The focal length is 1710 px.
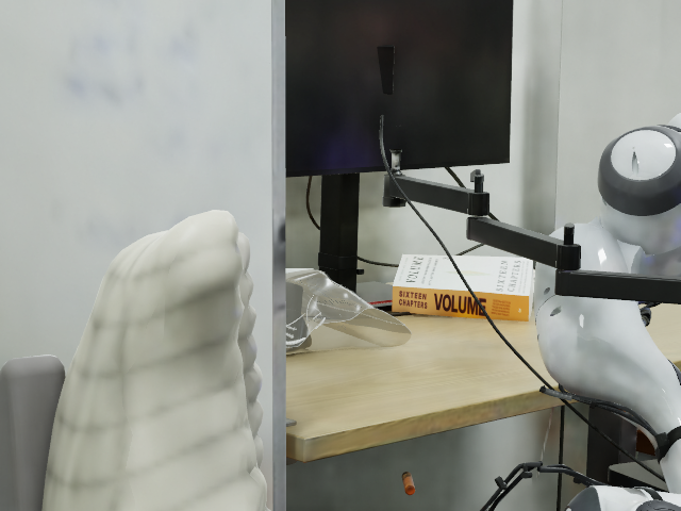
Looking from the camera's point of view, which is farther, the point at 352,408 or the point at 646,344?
the point at 352,408

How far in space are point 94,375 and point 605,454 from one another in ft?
5.88

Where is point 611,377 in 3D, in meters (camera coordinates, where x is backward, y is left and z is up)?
(-1.736, -0.274, -0.123)

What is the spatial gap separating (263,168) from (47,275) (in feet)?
1.46

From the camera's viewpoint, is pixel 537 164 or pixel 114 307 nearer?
pixel 114 307

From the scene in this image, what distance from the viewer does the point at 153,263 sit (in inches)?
51.13

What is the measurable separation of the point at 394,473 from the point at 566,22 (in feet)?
2.97

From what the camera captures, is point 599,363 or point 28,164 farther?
point 28,164

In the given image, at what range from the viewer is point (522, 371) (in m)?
2.29

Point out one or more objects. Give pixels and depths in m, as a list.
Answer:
- clear plastic bag [318,323]: 2.372 m

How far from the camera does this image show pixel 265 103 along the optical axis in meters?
1.83

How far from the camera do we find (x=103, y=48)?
203.4 centimetres

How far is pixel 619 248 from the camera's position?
182.5 centimetres

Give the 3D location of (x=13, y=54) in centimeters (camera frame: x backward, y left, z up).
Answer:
(-217.4, 41.5, 25.4)

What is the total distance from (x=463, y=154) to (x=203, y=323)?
5.275ft

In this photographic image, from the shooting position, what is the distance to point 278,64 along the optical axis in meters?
1.83

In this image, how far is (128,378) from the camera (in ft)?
4.29

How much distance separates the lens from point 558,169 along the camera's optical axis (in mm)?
3278
